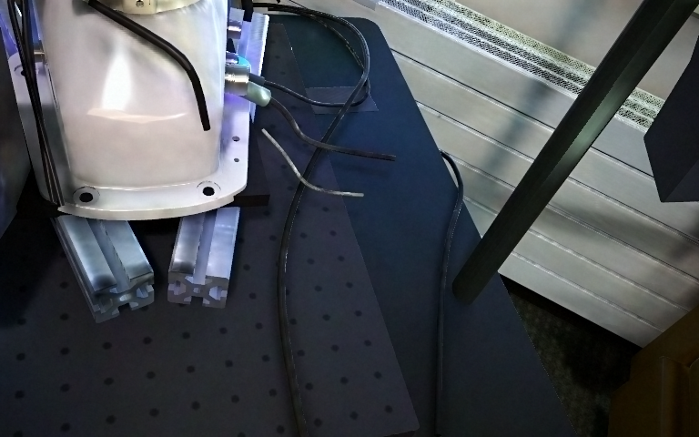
What's the camera's distance to the spot at x=481, y=213? (Unit: cm) Roughly is fine. Tell me briefly. Estimated at 124 centimeters.
Roughly how far is the spot at x=663, y=299 from the spot at x=77, y=269 in the actual scene? (Unit: cm) Roughly is fine. Answer in a sentence. I'd say 110 centimeters.
How far from the camera would you say the spot at x=246, y=159 is? (Unit: cm) Roughly is fine. Tell me briefly. 47 centimeters.
How far away from the viewer does the spot at x=77, y=269 sit? (Unit: cm) Roughly is fine. Tell me briefly. 41 centimeters, roughly.
Measured from the camera, is the spot at x=107, y=211 farther than the spot at x=409, y=106? No
In the actual world, the spot at x=246, y=159 is how far from the spot at x=481, y=213? (Unit: cm) Roughly is fine. Tell me briefly. ~84 centimeters
which is nearer, the spot at x=663, y=299 or the spot at x=407, y=157
Answer in a sentence. The spot at x=407, y=157 sits closer.
